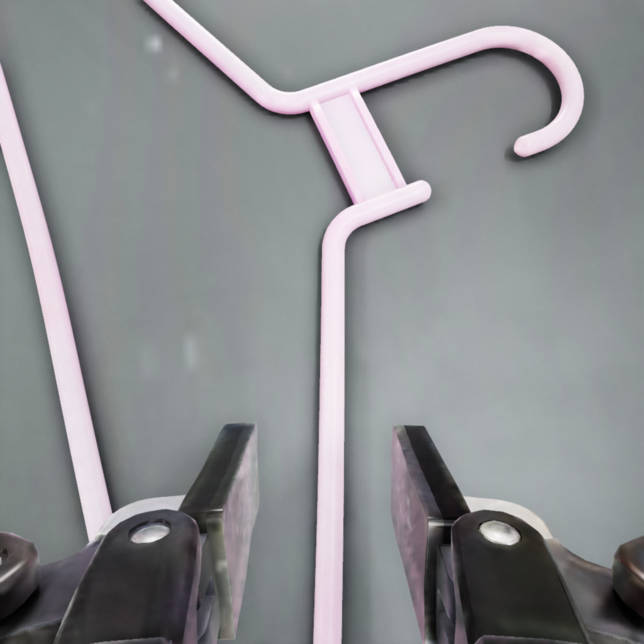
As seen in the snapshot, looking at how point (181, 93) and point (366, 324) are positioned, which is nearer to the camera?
point (366, 324)

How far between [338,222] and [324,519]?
0.290 ft

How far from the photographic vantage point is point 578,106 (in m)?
0.168

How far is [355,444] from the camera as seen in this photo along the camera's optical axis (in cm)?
14.3

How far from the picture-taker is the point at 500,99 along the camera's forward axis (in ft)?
0.584

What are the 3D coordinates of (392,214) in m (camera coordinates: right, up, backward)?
(0.024, 0.036, -0.164)

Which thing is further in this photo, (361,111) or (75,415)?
(361,111)

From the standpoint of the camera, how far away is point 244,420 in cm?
14.4

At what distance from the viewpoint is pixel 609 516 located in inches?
5.42

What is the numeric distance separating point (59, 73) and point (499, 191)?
0.539 feet

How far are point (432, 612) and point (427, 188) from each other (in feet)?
0.407

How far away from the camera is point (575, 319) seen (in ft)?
0.506

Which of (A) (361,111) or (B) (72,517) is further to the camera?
(A) (361,111)

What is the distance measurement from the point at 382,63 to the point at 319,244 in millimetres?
70

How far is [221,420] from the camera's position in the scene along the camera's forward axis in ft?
0.473

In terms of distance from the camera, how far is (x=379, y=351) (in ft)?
0.494

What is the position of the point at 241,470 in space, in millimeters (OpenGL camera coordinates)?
(-14, -26, -85)

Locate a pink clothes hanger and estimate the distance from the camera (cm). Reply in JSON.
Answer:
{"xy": [344, 139], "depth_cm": 16.7}
